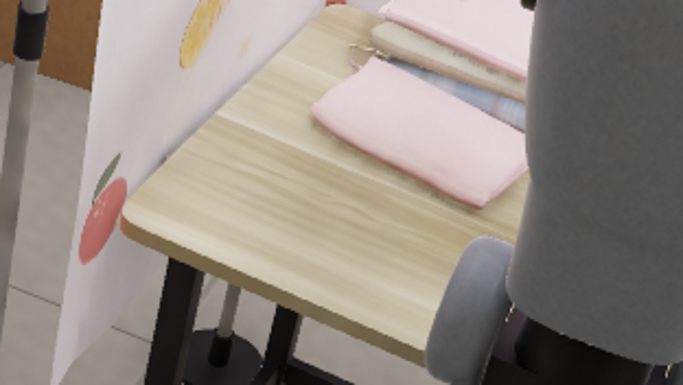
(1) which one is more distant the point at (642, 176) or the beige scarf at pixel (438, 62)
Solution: the beige scarf at pixel (438, 62)
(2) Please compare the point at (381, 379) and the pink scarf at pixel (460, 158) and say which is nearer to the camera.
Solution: the pink scarf at pixel (460, 158)
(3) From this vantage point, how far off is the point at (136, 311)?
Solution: 2.96 m
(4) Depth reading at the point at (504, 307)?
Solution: 1.63 m
